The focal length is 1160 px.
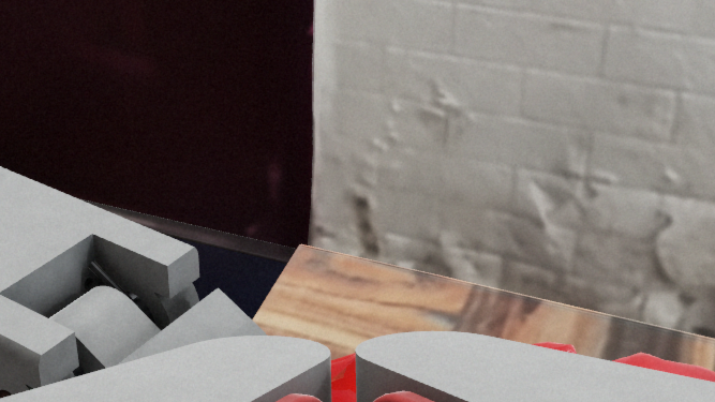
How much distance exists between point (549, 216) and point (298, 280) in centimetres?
104.4

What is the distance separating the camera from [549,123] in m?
1.604

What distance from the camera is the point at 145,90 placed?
71.87 inches

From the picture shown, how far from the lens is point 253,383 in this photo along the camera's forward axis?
4.94 inches

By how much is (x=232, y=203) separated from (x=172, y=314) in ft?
5.579

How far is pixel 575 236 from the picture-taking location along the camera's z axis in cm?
168.1

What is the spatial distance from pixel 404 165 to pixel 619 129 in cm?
31.7

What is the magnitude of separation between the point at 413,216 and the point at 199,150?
1.200 feet

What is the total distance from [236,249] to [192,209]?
0.107 meters

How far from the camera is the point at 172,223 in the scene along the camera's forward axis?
193.7 cm

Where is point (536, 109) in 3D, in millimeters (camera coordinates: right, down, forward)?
(244, -124, 1599)

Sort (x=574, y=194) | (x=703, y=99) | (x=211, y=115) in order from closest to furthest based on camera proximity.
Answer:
(x=703, y=99), (x=574, y=194), (x=211, y=115)

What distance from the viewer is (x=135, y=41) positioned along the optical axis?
5.849ft

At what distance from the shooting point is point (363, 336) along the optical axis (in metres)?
0.642

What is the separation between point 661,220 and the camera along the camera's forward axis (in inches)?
63.86

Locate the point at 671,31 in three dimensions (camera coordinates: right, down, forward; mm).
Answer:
(394, -213, 1482)

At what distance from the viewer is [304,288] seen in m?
0.675

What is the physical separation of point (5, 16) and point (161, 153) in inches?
13.13

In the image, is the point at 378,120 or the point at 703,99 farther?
the point at 378,120

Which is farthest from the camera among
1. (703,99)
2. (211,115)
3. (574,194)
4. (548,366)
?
(211,115)

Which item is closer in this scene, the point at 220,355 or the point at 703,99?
the point at 220,355

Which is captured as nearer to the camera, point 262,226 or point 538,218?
point 538,218

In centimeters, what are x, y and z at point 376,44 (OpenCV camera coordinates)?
(2.7, -22.0, 162.9)
